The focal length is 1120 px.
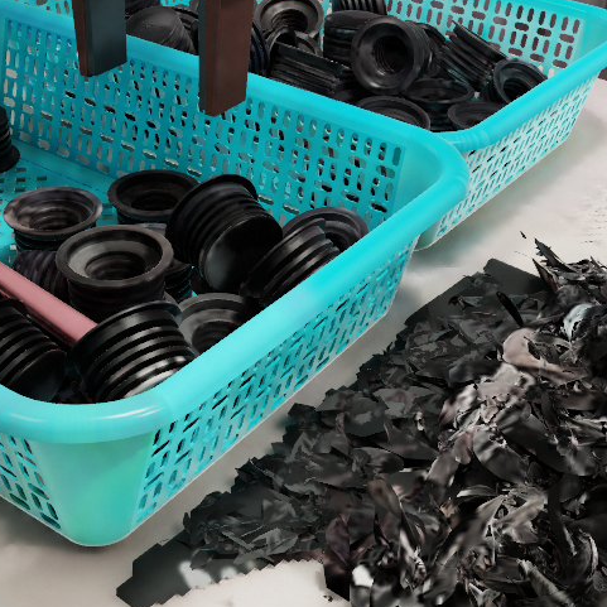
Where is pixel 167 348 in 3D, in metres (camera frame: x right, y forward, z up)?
(-0.039, 0.316, -0.013)

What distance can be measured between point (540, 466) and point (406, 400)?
2.24 inches

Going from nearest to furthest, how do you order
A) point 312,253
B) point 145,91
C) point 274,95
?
point 312,253, point 274,95, point 145,91

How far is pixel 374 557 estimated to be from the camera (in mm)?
311

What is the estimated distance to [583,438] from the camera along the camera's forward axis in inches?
13.37

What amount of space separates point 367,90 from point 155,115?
5.36 inches

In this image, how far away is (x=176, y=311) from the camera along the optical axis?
33.2cm

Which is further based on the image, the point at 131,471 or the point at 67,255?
the point at 67,255

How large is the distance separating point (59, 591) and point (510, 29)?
39.9 centimetres

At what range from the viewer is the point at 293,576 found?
0.324 m

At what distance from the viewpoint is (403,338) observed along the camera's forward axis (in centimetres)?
41.7

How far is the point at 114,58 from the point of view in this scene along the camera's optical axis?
0.436m

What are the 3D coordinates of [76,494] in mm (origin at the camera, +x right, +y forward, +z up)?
(-62, 304, -52)

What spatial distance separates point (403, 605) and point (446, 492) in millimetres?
43

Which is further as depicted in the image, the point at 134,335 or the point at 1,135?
the point at 1,135

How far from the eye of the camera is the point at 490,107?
55.4 cm

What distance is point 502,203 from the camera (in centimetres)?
52.1
